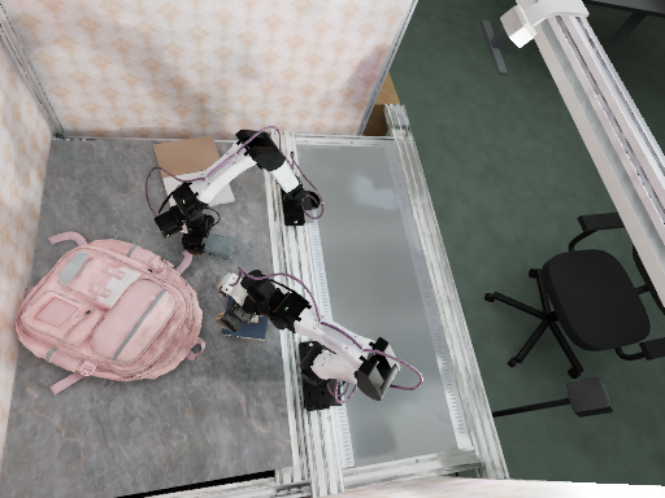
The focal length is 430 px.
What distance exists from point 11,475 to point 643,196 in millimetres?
1390

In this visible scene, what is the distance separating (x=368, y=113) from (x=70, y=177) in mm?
1064

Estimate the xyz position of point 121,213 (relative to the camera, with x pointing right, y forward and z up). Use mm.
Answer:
(-675, 1384, 114)

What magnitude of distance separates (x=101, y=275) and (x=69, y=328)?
0.163m

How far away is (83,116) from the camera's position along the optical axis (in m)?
1.460

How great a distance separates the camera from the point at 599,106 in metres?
0.567

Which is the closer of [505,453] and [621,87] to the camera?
[621,87]

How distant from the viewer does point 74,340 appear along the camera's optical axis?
1126 mm

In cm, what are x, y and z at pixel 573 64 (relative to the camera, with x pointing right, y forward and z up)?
(33.7, 60.5, 25.9)

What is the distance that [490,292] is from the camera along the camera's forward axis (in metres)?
2.490

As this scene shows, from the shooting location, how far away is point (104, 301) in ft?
3.907

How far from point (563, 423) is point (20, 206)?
8.275 feet

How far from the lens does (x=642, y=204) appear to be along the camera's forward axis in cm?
53.3

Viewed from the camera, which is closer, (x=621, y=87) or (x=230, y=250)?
(x=621, y=87)

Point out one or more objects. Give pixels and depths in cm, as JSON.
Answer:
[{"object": "pink backpack", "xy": [124, 300], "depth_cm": 118.9}]

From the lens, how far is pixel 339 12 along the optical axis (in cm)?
125.7

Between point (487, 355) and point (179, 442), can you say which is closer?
point (179, 442)

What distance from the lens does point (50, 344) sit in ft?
3.684
